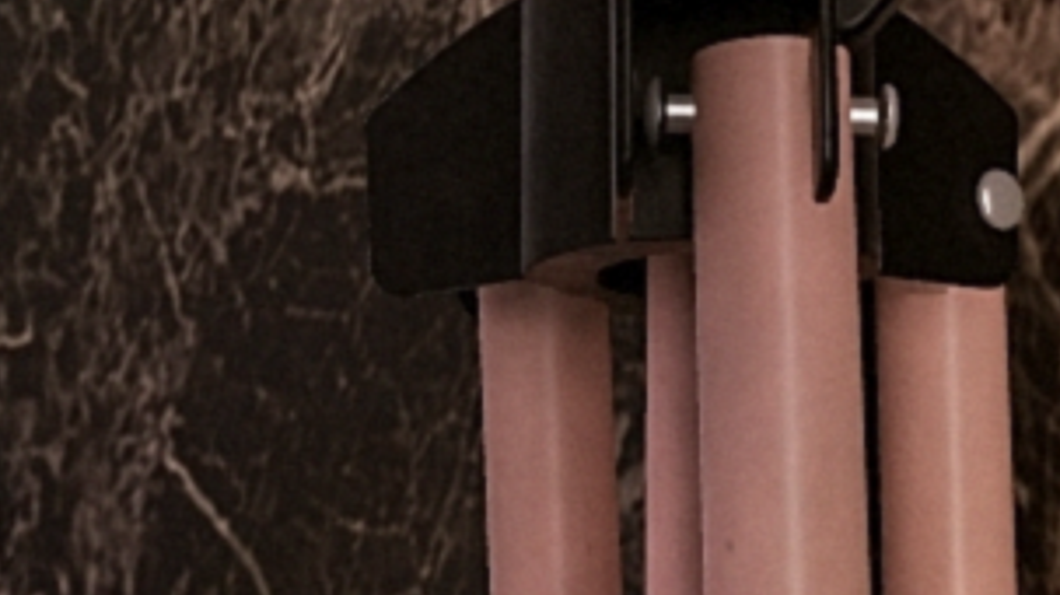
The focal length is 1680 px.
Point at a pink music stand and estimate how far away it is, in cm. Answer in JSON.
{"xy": [690, 5], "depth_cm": 14.1}
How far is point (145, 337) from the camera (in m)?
0.263
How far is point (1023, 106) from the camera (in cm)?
18.3
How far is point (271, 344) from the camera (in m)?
0.246
